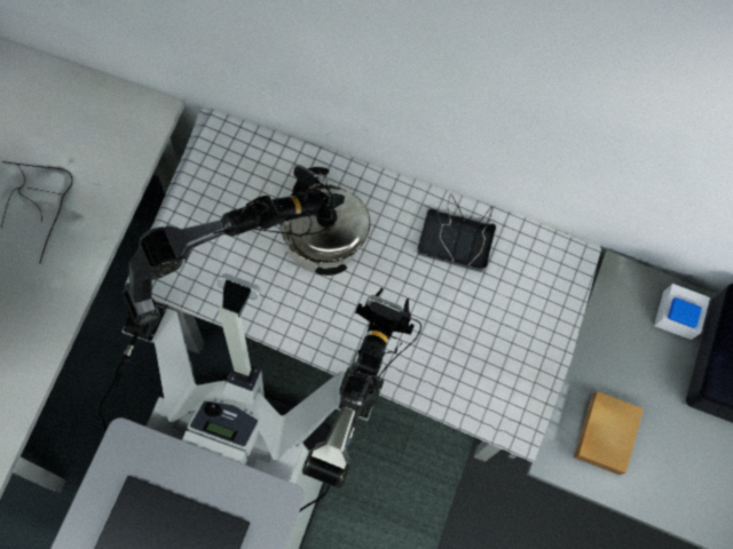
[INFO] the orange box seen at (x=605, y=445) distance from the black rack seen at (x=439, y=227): 0.74 metres
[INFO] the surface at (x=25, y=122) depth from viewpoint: 2.68 metres
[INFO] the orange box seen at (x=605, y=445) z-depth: 2.43 metres
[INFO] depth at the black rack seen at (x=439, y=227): 2.65 metres
